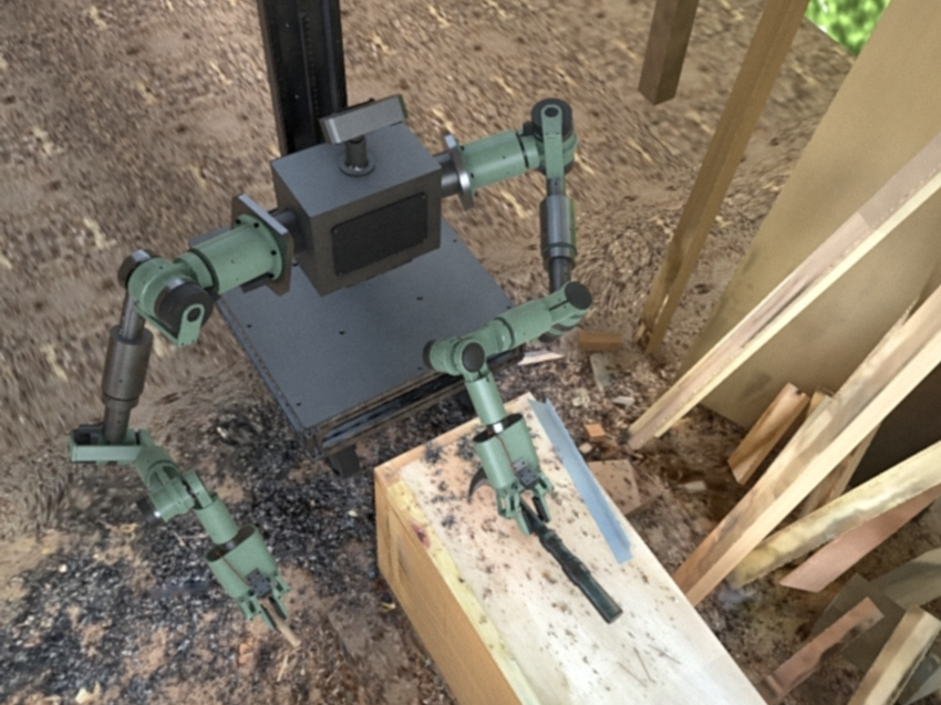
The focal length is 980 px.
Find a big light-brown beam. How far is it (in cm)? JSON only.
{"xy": [922, 337], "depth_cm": 154.2}
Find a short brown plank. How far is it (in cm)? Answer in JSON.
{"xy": [769, 436], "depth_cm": 235.9}
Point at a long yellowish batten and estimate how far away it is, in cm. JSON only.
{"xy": [906, 481], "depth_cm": 189.1}
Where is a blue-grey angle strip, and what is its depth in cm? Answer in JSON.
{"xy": [572, 464], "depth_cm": 189.6}
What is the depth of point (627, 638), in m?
1.70
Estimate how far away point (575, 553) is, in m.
1.78
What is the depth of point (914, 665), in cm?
197.6
